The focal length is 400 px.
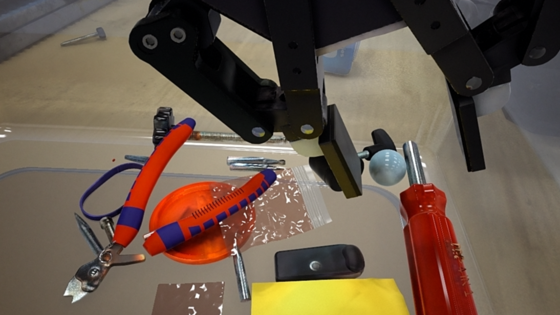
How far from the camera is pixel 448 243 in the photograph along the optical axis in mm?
204

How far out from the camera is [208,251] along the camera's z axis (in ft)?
0.75

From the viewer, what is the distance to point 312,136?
0.496 feet

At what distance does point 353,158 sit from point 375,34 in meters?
0.07

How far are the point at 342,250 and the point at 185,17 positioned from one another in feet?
0.50

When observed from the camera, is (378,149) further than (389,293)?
Yes

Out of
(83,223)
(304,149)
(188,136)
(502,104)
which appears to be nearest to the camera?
(502,104)

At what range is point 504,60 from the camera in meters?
0.12

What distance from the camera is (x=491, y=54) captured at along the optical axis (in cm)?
12.3

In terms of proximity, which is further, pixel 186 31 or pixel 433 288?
pixel 433 288

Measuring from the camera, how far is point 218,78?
0.14m

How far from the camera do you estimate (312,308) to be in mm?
196

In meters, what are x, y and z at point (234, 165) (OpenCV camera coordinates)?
(-0.031, 0.006, 0.281)

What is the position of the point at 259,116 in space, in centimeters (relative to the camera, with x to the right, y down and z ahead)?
(-0.8, -1.5, 14.8)

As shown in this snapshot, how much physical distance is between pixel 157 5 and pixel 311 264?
14.8 centimetres

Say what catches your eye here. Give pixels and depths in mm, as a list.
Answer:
- black rounded block (296, 265): 217 mm
- clear plastic packet (297, 206): 250 mm
- pale blue ball (383, 170): 258 mm
- side cutter (133, 223): 229 mm
- long thumb screw (165, 123): 270 mm
- red nut driver (446, 314): 173 mm

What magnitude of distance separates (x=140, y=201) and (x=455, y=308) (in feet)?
0.57

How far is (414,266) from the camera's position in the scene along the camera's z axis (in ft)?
0.67
